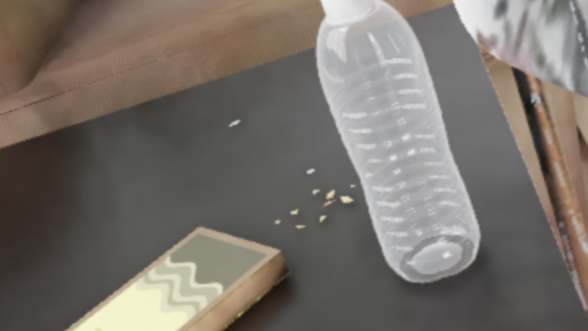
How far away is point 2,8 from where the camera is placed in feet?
4.164

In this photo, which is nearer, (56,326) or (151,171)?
(56,326)

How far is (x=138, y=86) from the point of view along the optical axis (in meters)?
1.233

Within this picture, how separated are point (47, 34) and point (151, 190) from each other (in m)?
0.533

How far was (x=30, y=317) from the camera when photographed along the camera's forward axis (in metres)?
0.814

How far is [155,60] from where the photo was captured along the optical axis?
4.026 ft

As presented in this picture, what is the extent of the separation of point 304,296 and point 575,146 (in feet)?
2.128

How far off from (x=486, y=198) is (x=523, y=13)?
23.3 centimetres

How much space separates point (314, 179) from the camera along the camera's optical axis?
84.8 centimetres

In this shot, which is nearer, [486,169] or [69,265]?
[486,169]

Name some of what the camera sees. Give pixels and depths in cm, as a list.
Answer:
- book [197, 289]: 73.0 cm
- clear bottle [423, 239]: 65.9 cm

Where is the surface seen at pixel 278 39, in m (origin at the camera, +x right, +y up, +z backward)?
(-0.017, 0.137, -1.197)

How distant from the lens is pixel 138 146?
1.021 metres

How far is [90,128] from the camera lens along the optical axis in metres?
1.103

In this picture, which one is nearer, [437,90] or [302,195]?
[302,195]

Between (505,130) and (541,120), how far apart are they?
0.724ft

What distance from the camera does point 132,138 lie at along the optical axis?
1.043 meters

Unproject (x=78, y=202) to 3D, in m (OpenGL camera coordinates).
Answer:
(-0.188, -0.032, -0.960)
